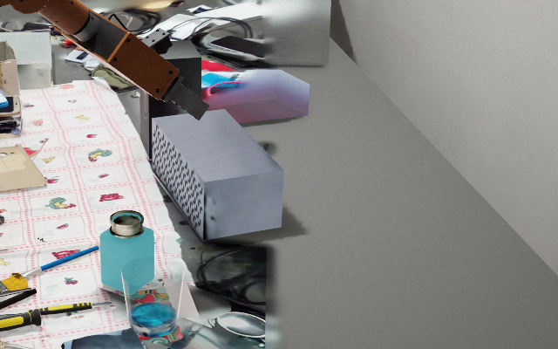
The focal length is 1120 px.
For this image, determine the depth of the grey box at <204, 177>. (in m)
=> 1.6 meters
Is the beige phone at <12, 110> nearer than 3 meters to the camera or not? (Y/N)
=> Y
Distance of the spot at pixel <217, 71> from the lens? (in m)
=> 2.1 meters
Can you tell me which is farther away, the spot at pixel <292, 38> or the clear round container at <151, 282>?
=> the spot at pixel <292, 38>
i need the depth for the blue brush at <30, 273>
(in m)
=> 1.5 meters
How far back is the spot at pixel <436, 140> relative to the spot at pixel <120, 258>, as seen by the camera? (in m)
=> 0.9 meters
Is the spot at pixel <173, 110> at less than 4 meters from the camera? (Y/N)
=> Y
